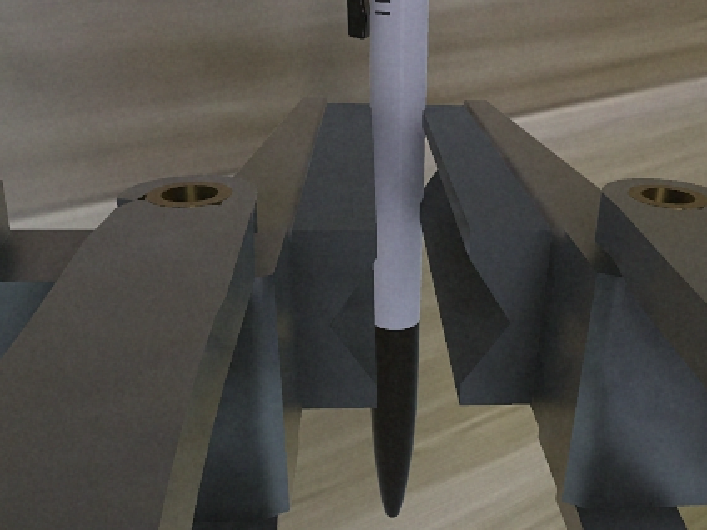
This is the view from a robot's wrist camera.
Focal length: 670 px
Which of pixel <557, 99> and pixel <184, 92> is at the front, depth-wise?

Pixel <184, 92>

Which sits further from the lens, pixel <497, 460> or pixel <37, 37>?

Pixel <497, 460>

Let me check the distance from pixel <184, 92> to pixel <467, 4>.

Around 8.8 centimeters

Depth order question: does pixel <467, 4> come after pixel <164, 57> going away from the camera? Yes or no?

Yes

